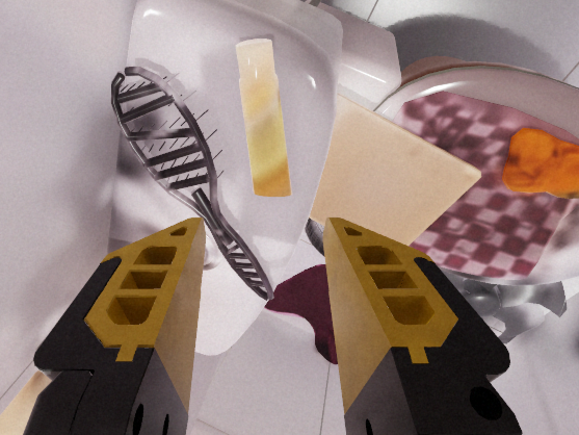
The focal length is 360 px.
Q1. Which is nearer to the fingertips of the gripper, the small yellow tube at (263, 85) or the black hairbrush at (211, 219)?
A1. Between the small yellow tube at (263, 85) and the black hairbrush at (211, 219), the end effector is closest to the small yellow tube.

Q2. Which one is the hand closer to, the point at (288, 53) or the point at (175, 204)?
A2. Among the point at (288, 53) and the point at (175, 204), the end effector's fingertips are closer to the point at (288, 53).

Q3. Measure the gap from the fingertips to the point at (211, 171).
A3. The point at (211, 171) sits 118 millimeters from the gripper's fingertips.

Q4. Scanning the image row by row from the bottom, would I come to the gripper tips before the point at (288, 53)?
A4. Yes.

